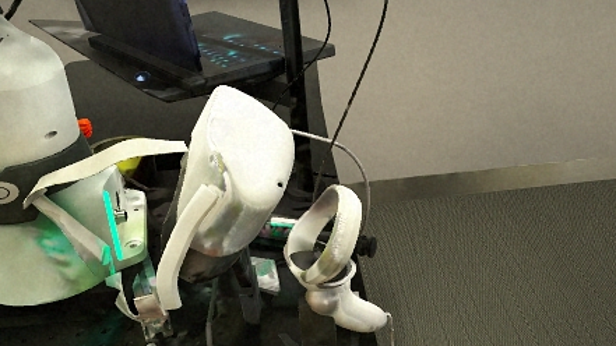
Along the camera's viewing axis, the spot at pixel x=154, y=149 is 61 centimetres out.
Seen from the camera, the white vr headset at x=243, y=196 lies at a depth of 56 centimetres.
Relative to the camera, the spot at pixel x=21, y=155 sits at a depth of 64 centimetres.
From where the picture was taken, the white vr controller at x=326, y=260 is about 57 centimetres away.
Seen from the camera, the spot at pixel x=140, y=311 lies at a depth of 60 centimetres.
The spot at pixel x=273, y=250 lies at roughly 83 centimetres from the camera.
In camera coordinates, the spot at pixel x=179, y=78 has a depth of 86 centimetres.
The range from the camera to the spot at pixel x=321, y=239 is 80 centimetres.
